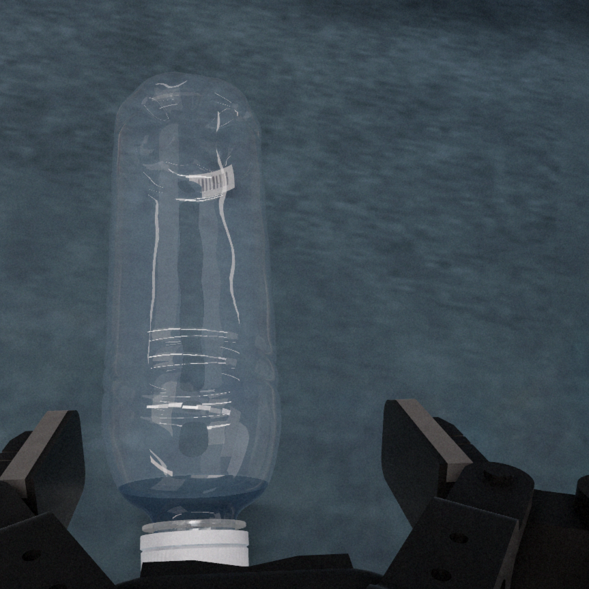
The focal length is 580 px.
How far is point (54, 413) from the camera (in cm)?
14.0
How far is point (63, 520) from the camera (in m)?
0.13
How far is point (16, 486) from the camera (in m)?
0.11
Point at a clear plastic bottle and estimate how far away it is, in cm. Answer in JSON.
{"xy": [191, 461], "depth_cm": 15.3}
